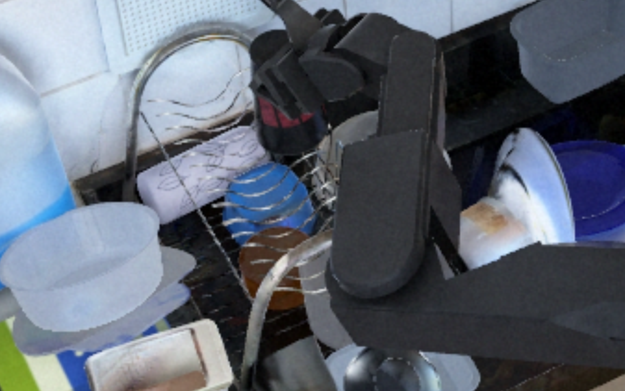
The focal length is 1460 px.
### I want the one farther from the camera, point (x=559, y=269) or point (x=544, y=375).
Point (x=544, y=375).

### Which one is closer up, the grey plastic container at (x=596, y=25) or the translucent jug at (x=13, y=180)?
The translucent jug.

### In the actual world, the clear plastic bowl at (x=108, y=264) is how far from the grey plastic container at (x=596, y=25)?
79cm.

### Find the distance between the clear plastic bowl at (x=108, y=264) and the camera.
171cm.

### Give me the range from the camera to point (x=299, y=384).
157cm.

### Point (x=145, y=199) or point (x=47, y=373), farther from camera?
Point (x=145, y=199).

### What's the distance from my viewpoint to point (x=345, y=117)?
196cm.

### What's the camera's distance to point (x=562, y=195)?
178cm.

